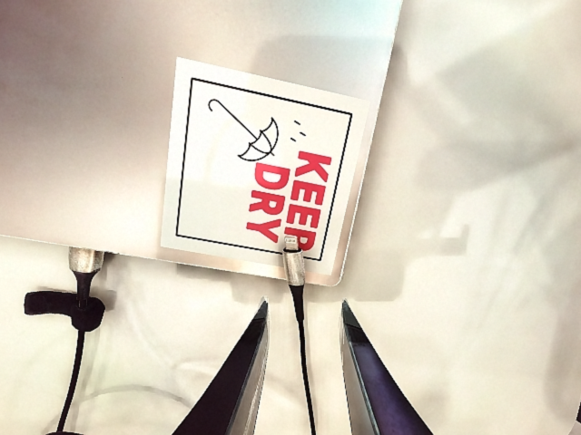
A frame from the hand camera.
**Say the depth of the black charging cable at <69, 395>. Report lengths in m.**
about 0.149m

**Camera distance of the surface at <243, 178>? Report lengths in m.**
about 0.110m

**The charging plug at <292, 272> is how far from the camera? Report lengths in m.**
about 0.110m

**From the camera, how far is the surface at <401, 338>? Report lengths in m.**
about 0.146m

**What is the depth value of the surface at <532, 208>? Report lengths in m.**
about 0.126m

